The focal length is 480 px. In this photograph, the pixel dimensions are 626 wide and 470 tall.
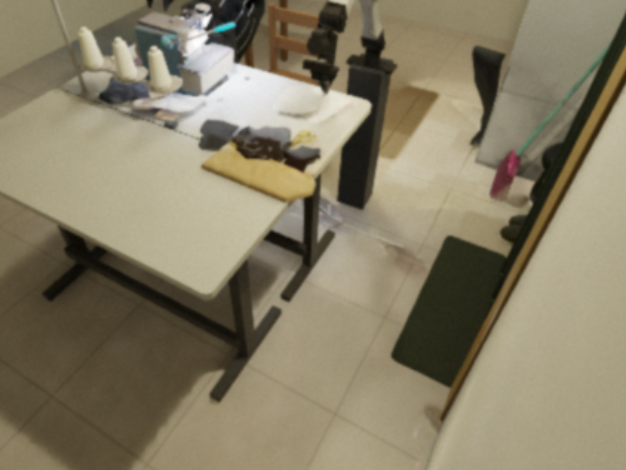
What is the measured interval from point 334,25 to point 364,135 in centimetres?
69.2

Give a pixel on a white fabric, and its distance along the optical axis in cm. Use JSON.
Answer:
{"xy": [309, 101], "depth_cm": 166.5}

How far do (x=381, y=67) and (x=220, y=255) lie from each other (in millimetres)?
1137

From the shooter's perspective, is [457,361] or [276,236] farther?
[276,236]

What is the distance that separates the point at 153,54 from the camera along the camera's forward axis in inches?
57.34

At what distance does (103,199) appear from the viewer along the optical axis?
53.01 inches

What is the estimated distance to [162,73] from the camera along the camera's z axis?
1.497m

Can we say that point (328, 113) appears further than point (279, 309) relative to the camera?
No

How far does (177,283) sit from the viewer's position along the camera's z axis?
1.167 m

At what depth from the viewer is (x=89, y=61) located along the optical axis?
1.602 metres

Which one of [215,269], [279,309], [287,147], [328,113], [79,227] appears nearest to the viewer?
[215,269]

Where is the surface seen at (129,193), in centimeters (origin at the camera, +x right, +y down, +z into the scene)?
(-53.6, -12.1, 136.7)

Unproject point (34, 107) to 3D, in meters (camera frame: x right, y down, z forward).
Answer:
(-1.010, -0.463, 1.667)

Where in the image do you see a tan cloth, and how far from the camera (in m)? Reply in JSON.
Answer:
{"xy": [272, 177], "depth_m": 1.406}

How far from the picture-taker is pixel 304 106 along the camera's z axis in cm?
165.8

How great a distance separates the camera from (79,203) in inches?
52.40

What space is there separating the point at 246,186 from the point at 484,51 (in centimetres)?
166.1

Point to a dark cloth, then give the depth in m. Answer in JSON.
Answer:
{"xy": [258, 144], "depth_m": 1.519}

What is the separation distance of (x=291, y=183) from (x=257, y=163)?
0.449 feet

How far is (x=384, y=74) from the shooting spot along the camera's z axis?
1.925 m
